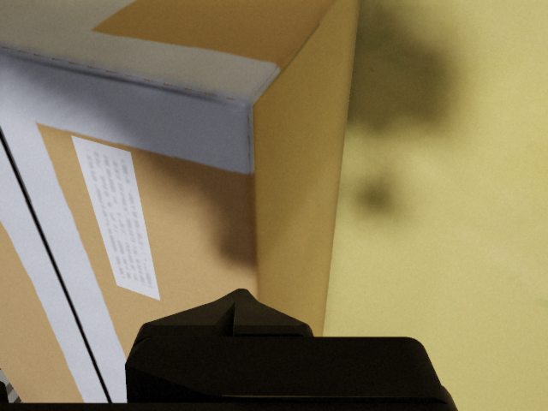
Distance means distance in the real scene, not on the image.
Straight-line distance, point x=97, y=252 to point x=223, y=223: 9.4 centimetres.
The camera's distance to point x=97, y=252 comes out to 28.9 centimetres.
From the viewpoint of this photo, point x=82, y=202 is 26.4 centimetres away.
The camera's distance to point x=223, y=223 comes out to 23.2 centimetres.
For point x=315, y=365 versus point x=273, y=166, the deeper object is point x=273, y=166.
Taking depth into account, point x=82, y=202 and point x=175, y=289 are 6.5 centimetres apart.
